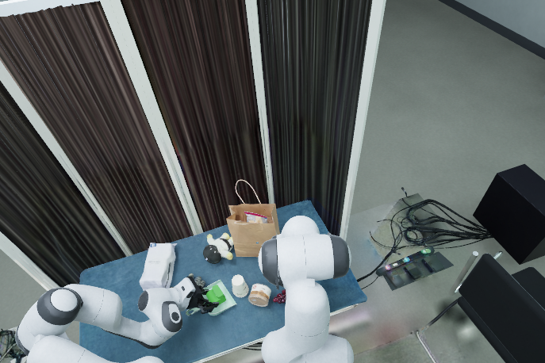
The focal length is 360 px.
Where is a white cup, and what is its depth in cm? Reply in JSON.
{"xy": [237, 284], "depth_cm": 147.8}
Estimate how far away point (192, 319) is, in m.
1.494
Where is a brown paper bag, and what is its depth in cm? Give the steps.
Pixel: (255, 231)
Opposite edges: (226, 221), (276, 214)
Size in pixels = sqrt((276 - 226)^2 + (221 - 214)^2) = 50 px
Actual size: about 21.4 cm
Distance from the camera = focal length * actual size / size in pixels = 360 * 21.4 / 50 = 154.1 cm
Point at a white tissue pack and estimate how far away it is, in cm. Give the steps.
Pixel: (155, 270)
Opposite edges: (145, 264), (173, 269)
Size in pixels = sqrt((173 - 145)^2 + (269 - 264)^2) = 28 px
Actual size: about 13.1 cm
Distance from the camera = focal length * actual size / size in pixels = 360 * 13.1 / 28 = 168.4 cm
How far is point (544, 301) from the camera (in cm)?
161.0
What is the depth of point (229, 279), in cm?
159.4
